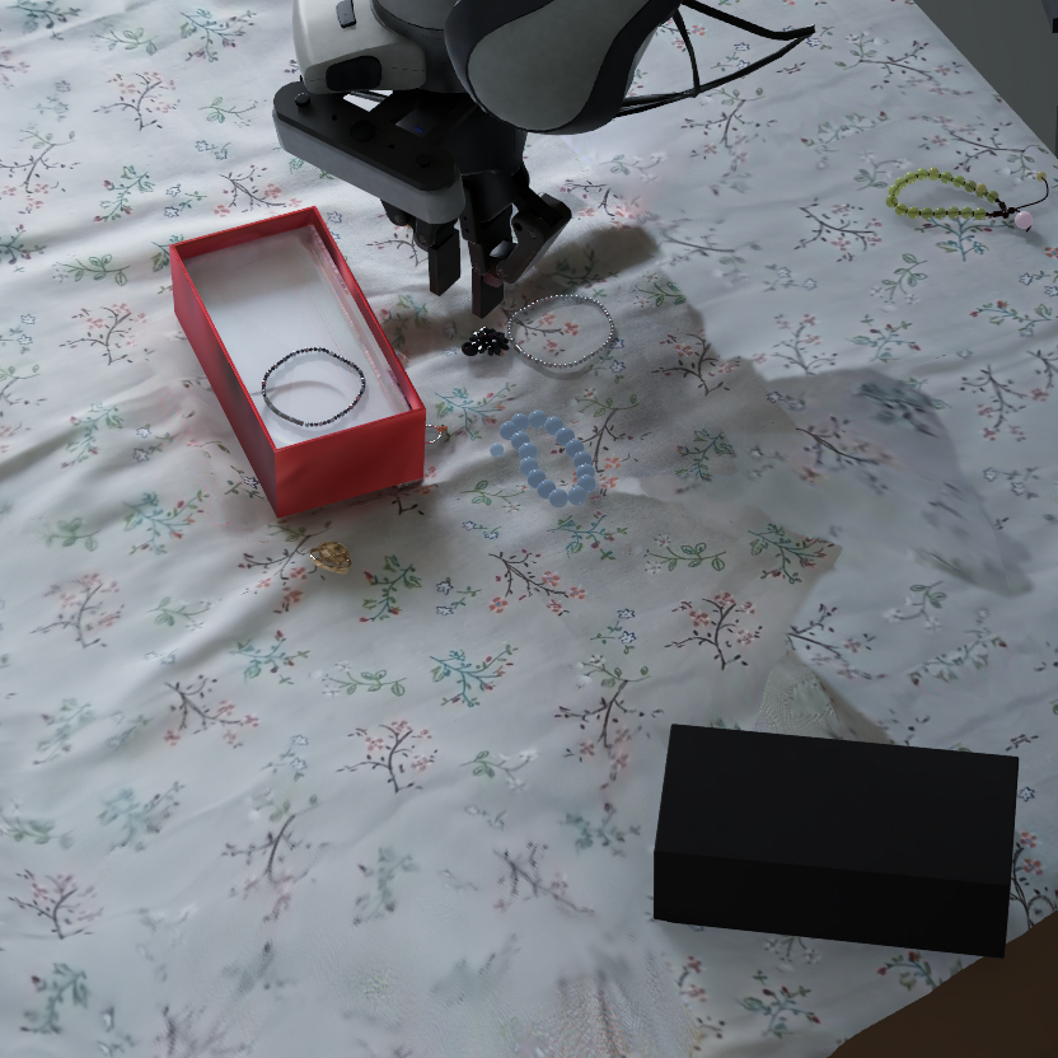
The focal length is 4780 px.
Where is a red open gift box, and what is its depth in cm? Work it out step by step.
Location: (280, 309)
Edge pixels: (218, 400), (377, 320)
Span in pixels = √((377 − 218)² + (400 − 320)²) = 178 px
True span ≈ 10.6 cm
Depth = focal length × true span ÷ span in pixels = 4780 × 10.6 ÷ 178 = 284.7 cm
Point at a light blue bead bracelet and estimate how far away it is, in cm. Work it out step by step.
Location: (522, 441)
Edge pixels: (524, 475), (577, 440)
Span in pixels = √((577 − 524)² + (475 − 440)²) = 64 px
True span ≈ 3.8 cm
Depth = focal length × true span ÷ span in pixels = 4780 × 3.8 ÷ 64 = 283.8 cm
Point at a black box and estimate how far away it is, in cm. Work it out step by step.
Location: (728, 839)
Edge pixels: (657, 823), (1012, 857)
Span in pixels = √((1012 − 657)² + (857 − 823)²) = 357 px
True span ≈ 18.5 cm
Depth = focal length × true span ÷ span in pixels = 4780 × 18.5 ÷ 357 = 247.7 cm
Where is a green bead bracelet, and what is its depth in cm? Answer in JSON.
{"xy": [908, 178], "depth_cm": 292.1}
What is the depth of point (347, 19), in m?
2.589
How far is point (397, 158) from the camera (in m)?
2.569
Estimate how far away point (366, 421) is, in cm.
276.2
